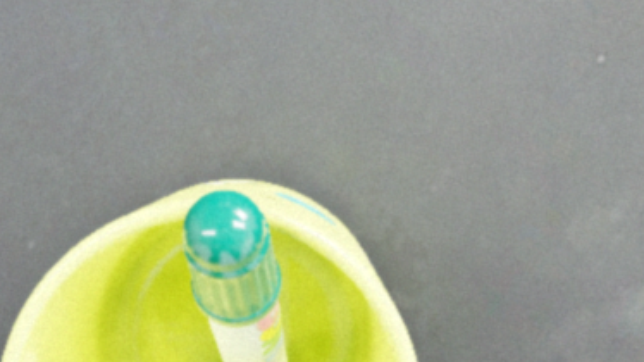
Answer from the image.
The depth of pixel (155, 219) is 184 mm.
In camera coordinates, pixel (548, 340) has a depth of 284 mm.
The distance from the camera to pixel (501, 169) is 281 mm.
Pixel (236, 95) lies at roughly 278 mm from the camera.
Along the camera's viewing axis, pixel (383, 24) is 278 mm out.
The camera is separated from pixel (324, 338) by 273 mm.
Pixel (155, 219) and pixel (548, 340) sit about 149 mm from each other.
